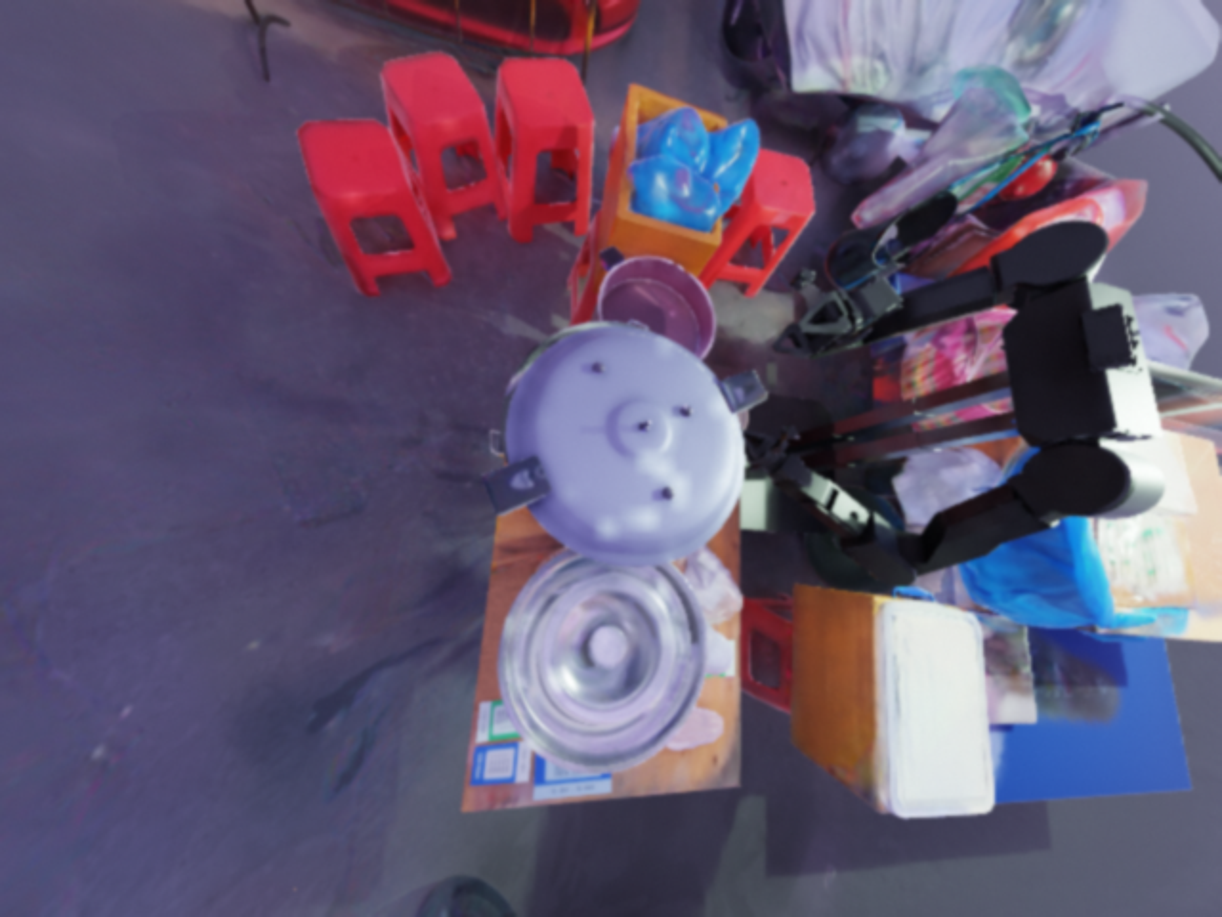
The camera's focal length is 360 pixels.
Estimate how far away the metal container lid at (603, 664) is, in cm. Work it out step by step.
Actual size ≈ 31.3 cm
Endpoints: (498, 650), (704, 678)
Size in pixels = sqrt((704 - 498)^2 + (678 - 650)^2) = 208 px
Depth = focal length * actual size / size in pixels = 360 * 31.3 / 208 = 54.2 cm
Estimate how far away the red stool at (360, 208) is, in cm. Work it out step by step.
Actual size ≈ 32.9 cm
Endpoints: (326, 224), (415, 185)
Size in pixels = sqrt((415 - 326)^2 + (224 - 185)^2) = 97 px
Depth = focal length * actual size / size in pixels = 360 * 32.9 / 97 = 122.1 cm
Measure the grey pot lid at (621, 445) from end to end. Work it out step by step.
Actual size ≈ 35.0 cm
Endpoints: (509, 402), (740, 491)
Size in pixels = sqrt((740 - 509)^2 + (491 - 402)^2) = 248 px
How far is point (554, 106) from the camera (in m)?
1.325
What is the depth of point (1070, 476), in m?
0.591
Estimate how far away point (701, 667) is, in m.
0.560
